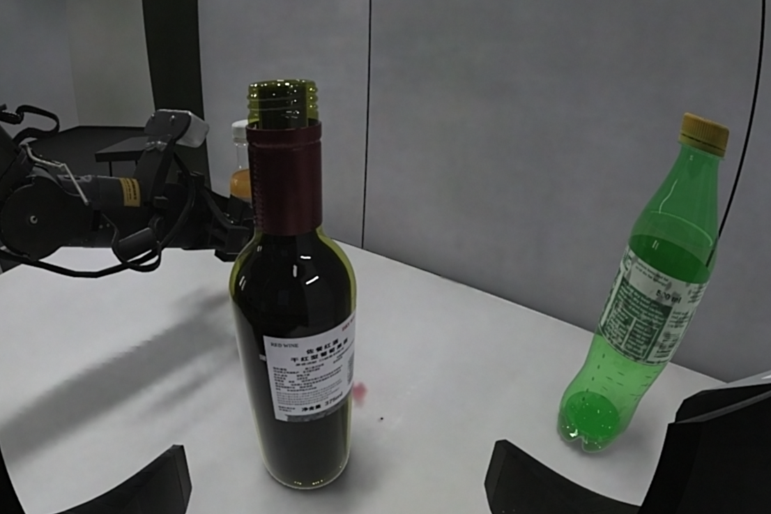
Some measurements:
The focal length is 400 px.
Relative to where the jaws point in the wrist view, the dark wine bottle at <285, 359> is 18 millimeters up.
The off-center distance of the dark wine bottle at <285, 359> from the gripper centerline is 23 millimeters to the left.
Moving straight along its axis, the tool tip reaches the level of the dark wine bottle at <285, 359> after 57 millimeters.
